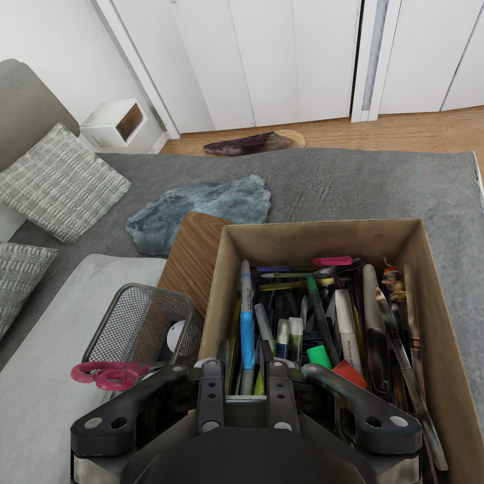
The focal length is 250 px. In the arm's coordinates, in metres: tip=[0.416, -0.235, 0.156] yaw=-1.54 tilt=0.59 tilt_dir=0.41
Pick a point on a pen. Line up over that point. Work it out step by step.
Pen: pixel (310, 283)
Going straight down, the gripper lands at: (262, 364)
Error right in the image ≈ 0.059 m
Error up in the image ≈ 0.084 m
Image right, in the arm's axes = (cos(yaw), sin(yaw)) = (cos(-1.54), sin(-1.54)) = (0.031, -1.000)
Image up, in the arm's axes = (-sin(yaw), cos(yaw)) = (1.000, 0.031)
Move = error right × image right + error up × image up = 0.059 × (0.031, -1.000) + 0.084 × (1.000, 0.031) = (0.086, -0.056) m
Target = tip + move = (0.416, -0.235) + (0.086, -0.056) = (0.502, -0.291) m
Distance to move = √(0.086² + (-0.056)²) = 0.103 m
Already lined up (within 0.02 m)? 0.103 ≥ 0.02, so no
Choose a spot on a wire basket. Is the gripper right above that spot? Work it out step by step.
Wire basket: pixel (165, 352)
Going straight down, the gripper lands at: (262, 364)
Error right in the image ≈ -0.143 m
Error up in the image ≈ 0.025 m
Image right, in the arm's axes = (cos(yaw), sin(yaw)) = (cos(-1.54), sin(-1.54)) = (0.031, -1.000)
Image up, in the arm's axes = (-sin(yaw), cos(yaw)) = (1.000, 0.031)
Move = error right × image right + error up × image up = -0.143 × (0.031, -1.000) + 0.025 × (1.000, 0.031) = (0.021, 0.144) m
Target = tip + move = (0.416, -0.235) + (0.021, 0.144) = (0.437, -0.091) m
Distance to move = √(0.021² + 0.144²) = 0.146 m
Lined up (within 0.02 m)? 0.146 ≥ 0.02, so no
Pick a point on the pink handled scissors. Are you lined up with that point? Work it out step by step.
Pink handled scissors: pixel (129, 369)
Going straight down, the gripper lands at: (262, 364)
Error right in the image ≈ -0.129 m
Error up in the image ≈ -0.004 m
Image right, in the arm's axes = (cos(yaw), sin(yaw)) = (cos(-1.54), sin(-1.54)) = (0.031, -1.000)
Image up, in the arm's axes = (-sin(yaw), cos(yaw)) = (1.000, 0.031)
Move = error right × image right + error up × image up = -0.129 × (0.031, -1.000) + (-0.004) × (1.000, 0.031) = (-0.008, 0.129) m
Target = tip + move = (0.416, -0.235) + (-0.008, 0.129) = (0.408, -0.106) m
Distance to move = √((-0.008)² + 0.129²) = 0.129 m
Lined up (within 0.02 m)? 0.129 ≥ 0.02, so no
